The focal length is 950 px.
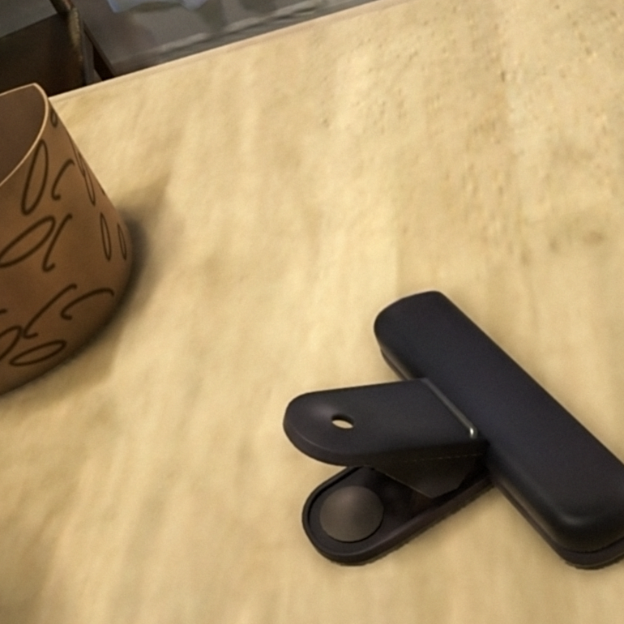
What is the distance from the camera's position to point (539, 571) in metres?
0.20

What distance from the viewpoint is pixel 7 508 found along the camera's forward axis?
0.27 metres

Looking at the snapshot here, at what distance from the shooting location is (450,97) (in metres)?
0.33

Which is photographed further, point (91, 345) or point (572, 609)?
point (91, 345)

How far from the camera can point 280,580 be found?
0.22m

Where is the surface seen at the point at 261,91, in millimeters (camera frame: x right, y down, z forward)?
(-20, -88, 376)

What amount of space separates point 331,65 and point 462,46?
54 mm

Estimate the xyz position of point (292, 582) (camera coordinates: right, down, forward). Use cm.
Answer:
(-0.4, 6.1, 22.0)

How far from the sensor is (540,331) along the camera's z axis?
242 millimetres

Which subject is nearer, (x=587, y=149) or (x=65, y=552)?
(x=65, y=552)

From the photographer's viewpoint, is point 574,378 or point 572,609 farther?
point 574,378

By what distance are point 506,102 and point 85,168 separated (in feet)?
0.46

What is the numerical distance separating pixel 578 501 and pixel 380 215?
0.421 feet

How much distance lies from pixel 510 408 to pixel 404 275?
70 mm

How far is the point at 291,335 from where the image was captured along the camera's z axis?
0.899 feet

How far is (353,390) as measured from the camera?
215mm

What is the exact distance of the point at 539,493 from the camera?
7.72 inches

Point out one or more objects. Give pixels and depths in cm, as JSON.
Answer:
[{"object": "black clip", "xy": [456, 382], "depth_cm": 22.3}, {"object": "chair", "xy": [9, 60], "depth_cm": 167.0}]
